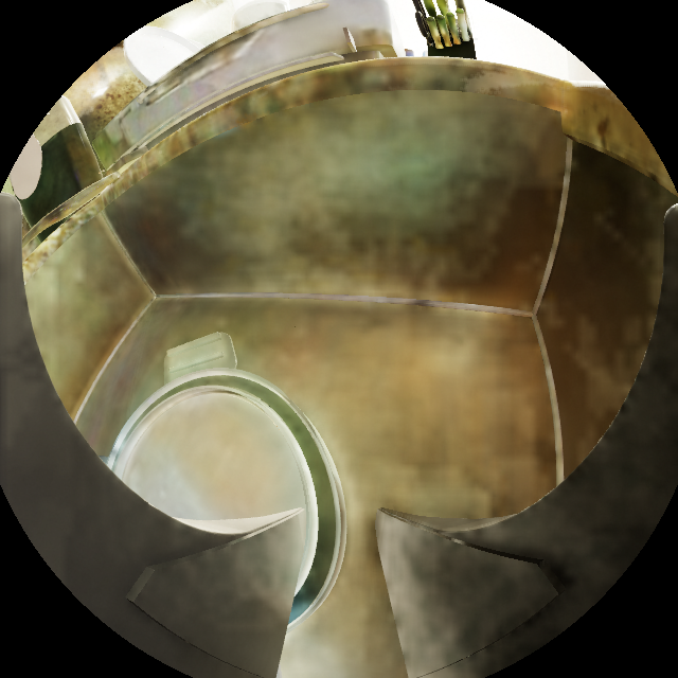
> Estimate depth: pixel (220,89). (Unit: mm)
It's 142 millimeters away.
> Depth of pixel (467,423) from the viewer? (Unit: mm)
Its depth is about 108 millimeters.
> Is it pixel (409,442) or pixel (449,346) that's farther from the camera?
Pixel (449,346) is more distant.
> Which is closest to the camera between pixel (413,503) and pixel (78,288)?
It looks like pixel (413,503) is nearer.
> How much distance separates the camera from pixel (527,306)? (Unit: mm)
Roughly 137 millimeters.
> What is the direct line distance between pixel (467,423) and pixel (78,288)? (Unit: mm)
That's roughly 342 millimeters.
